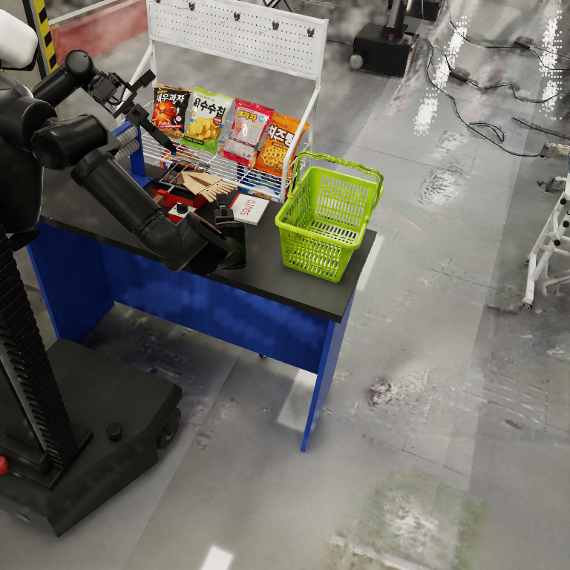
Prompt: At what distance from the camera does the snack rack at pixel x=321, y=41 appear, in m?
Response: 1.7

Prompt: How far does the camera sit from the grill at pixel x=162, y=195, in m?
Response: 1.6

Prompt: What distance separates the snack rack at pixel x=321, y=41 from the shrimp snack bag at pixel x=165, y=113, in m?
Response: 0.7

Prompt: I want to know how far the green chip snack bag at pixel x=205, y=122 is from the camera. Use m.
Response: 2.0

Prompt: Depth check: which is nearer the camera, the squid at pixel x=209, y=186 or the green shopping basket at pixel x=347, y=249?
Response: green shopping basket

Prompt: Could you estimate how far the shrimp snack bag at pixel x=165, y=113 is from the camera, in m?
Response: 2.0

